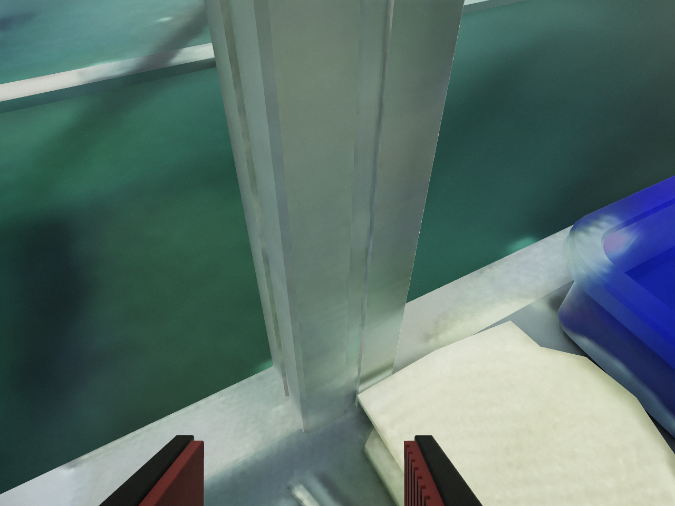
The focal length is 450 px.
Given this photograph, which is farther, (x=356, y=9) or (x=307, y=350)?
(x=307, y=350)

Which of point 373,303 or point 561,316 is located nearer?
point 373,303

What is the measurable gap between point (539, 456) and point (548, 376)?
4.3 cm

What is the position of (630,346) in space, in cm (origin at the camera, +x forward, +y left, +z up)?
(21.9, -14.1, -4.5)

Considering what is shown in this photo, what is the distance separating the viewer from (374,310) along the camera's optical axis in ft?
0.563

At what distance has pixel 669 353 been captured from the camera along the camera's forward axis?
18.6cm

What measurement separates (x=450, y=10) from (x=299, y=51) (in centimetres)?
3.7

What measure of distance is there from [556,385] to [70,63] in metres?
0.559

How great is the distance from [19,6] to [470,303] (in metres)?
0.723

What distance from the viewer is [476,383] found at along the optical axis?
218 mm

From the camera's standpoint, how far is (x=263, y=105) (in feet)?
0.315

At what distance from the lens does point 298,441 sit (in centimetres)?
21.7

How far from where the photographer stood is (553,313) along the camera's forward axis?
270 millimetres

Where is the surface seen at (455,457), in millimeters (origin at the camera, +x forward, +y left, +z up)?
(194, -51, -87)

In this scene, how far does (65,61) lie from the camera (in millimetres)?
503

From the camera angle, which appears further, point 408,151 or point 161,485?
point 408,151

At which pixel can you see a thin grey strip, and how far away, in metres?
(302, 495), 0.196 metres

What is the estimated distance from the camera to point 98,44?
53.5 centimetres
